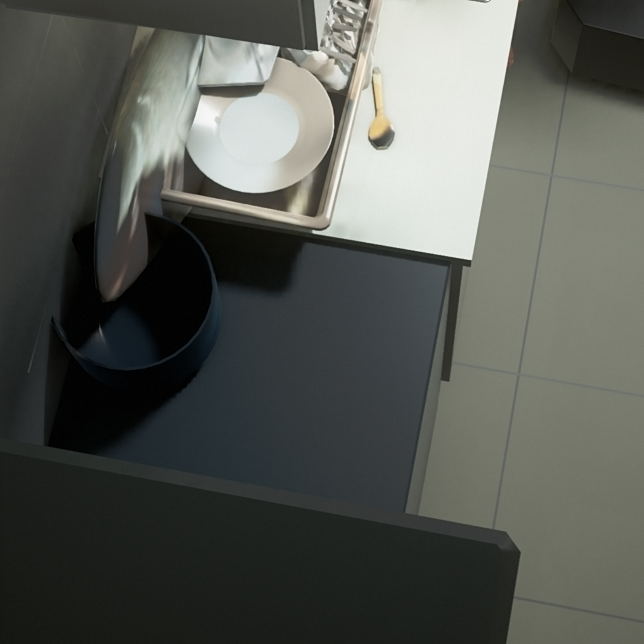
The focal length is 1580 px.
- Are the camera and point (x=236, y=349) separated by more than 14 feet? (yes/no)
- No.
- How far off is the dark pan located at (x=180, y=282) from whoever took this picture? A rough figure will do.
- 8 feet.
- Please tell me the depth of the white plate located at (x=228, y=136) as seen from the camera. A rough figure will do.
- 8 feet.
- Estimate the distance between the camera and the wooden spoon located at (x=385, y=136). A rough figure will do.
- 8 feet.
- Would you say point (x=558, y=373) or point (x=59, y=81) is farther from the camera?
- Point (x=558, y=373).
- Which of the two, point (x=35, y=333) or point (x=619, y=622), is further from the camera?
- Point (x=619, y=622).
